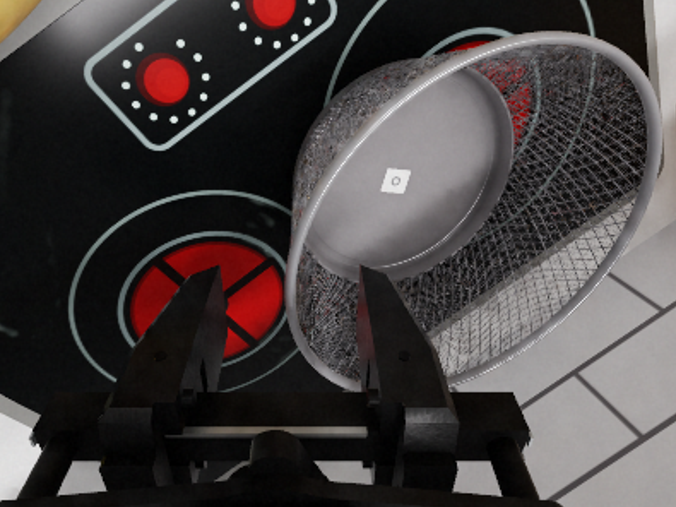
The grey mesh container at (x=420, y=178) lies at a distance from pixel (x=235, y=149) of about 7.5 centimeters.
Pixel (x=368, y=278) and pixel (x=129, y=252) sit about 9.0 centimeters from each other.
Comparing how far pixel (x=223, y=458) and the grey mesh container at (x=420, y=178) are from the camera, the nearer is pixel (x=223, y=458).
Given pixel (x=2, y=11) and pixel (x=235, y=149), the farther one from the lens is pixel (x=235, y=149).
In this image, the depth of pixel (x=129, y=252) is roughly 16.5 centimeters.
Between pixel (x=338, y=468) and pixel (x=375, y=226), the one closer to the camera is pixel (x=375, y=226).
